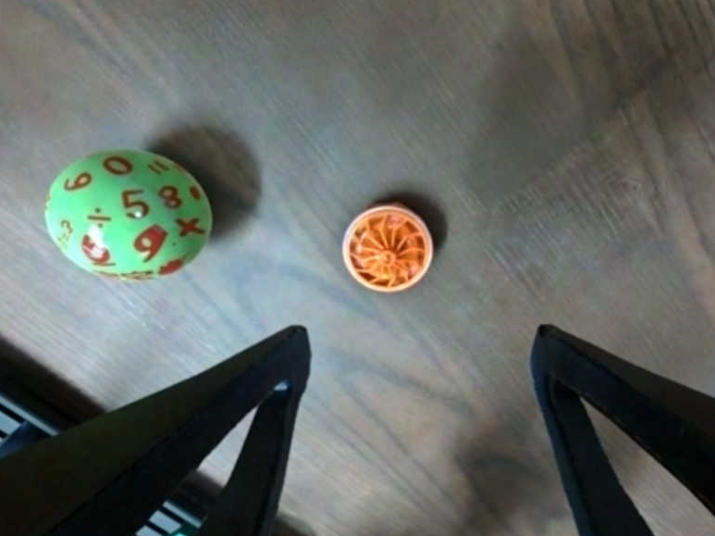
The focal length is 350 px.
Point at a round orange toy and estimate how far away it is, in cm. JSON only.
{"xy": [392, 245], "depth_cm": 19.0}
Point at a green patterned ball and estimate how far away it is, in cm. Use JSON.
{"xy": [117, 220], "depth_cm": 14.8}
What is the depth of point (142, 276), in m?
0.168
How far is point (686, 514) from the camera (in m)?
0.314
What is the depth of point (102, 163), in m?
0.152
